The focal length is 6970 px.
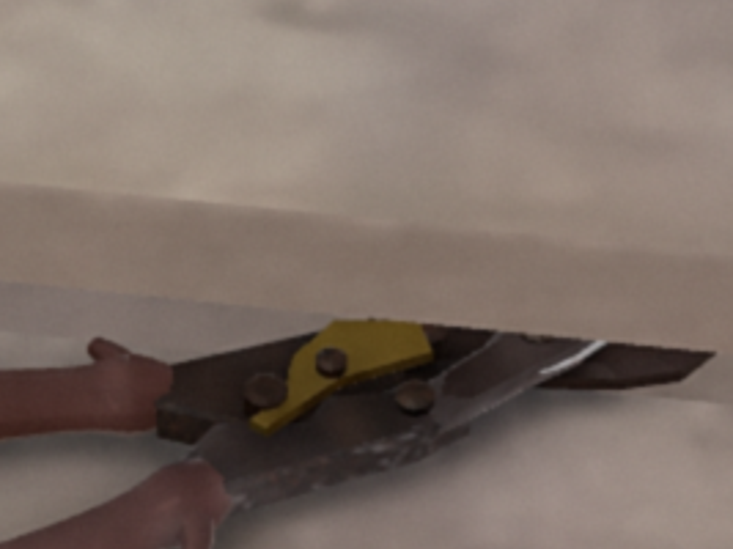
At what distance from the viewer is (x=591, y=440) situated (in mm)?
1678

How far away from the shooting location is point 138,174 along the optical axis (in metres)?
1.438

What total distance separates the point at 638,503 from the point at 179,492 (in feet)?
0.364

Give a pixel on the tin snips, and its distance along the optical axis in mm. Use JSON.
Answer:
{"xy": [311, 382], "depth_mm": 1665}

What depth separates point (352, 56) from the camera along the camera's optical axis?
1462 mm

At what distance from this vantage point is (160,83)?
4.777 feet

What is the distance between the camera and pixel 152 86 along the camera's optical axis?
145.6 centimetres

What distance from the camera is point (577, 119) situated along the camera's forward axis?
1.449 meters

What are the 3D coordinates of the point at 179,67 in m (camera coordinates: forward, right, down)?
(1.460, -0.039, -0.043)

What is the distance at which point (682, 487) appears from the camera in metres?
1.667

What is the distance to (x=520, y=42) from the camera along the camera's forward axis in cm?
146.5

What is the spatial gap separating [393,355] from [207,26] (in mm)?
219

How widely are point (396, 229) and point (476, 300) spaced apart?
25 millimetres

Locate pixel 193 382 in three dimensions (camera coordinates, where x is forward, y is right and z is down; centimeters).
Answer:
(167.1, -4.1, 2.6)

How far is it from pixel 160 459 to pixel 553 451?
0.094 meters
